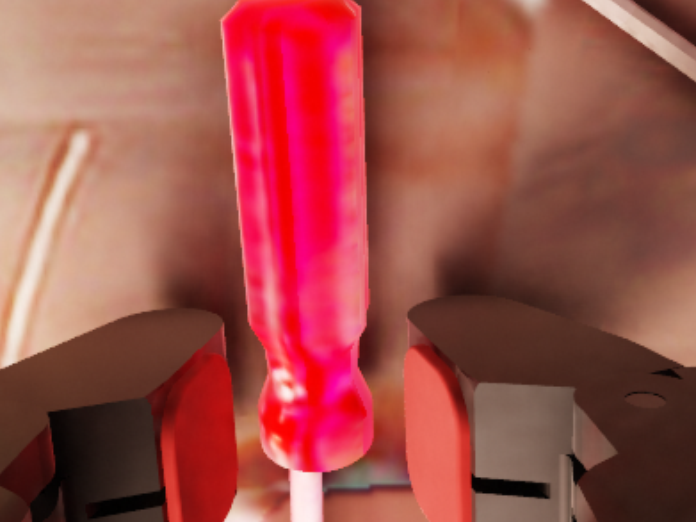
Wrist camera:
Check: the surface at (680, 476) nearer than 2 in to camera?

No

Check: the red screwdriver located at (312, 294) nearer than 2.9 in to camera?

No

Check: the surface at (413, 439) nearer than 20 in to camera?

Yes

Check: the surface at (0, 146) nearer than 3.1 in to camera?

No

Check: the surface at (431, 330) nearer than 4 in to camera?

No

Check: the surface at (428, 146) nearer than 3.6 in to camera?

No

